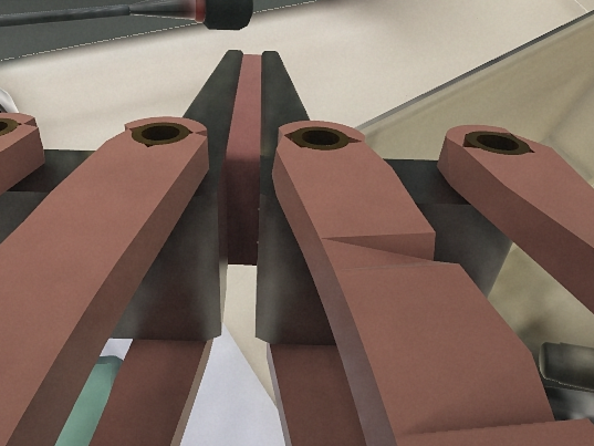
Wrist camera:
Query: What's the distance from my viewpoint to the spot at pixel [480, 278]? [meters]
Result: 0.049 meters.
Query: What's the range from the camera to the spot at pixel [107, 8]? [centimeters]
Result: 21.6 centimeters.
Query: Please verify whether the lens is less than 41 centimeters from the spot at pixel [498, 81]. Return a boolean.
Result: True
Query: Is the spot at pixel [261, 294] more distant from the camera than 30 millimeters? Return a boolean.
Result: True
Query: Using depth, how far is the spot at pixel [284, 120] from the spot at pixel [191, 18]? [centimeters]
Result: 21.9 centimeters.
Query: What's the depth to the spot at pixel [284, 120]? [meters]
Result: 0.060 meters.
